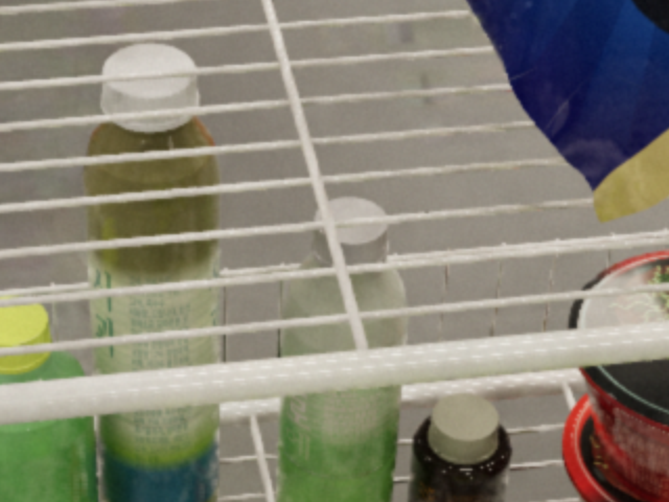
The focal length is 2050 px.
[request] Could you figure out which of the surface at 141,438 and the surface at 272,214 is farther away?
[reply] surface at 272,214
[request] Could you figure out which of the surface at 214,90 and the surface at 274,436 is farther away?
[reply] surface at 214,90
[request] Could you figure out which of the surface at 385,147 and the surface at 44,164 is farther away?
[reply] surface at 385,147
